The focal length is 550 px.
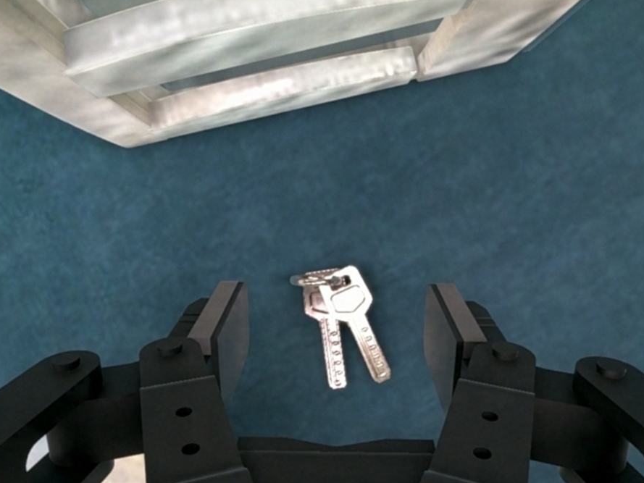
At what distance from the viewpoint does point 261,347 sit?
0.203 metres

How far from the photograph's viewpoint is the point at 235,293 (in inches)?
5.59

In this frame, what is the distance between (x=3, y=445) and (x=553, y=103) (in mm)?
194

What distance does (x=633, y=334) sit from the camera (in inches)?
7.91

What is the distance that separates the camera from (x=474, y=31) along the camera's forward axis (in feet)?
0.512

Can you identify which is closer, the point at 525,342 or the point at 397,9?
the point at 397,9

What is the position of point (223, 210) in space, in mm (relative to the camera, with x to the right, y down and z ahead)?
(-36, -11, 203)

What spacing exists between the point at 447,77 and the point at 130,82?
0.116 metres

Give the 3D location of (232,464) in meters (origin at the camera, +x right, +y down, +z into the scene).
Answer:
(-0.012, 0.029, 0.071)

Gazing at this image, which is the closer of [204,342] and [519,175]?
[204,342]

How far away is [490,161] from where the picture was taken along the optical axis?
201 mm

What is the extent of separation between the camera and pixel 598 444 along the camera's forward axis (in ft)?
0.334

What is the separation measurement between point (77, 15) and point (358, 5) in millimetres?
68

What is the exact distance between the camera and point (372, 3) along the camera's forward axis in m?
0.121

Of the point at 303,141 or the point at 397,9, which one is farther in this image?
the point at 303,141

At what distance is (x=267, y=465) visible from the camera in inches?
3.14

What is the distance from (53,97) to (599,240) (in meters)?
0.182

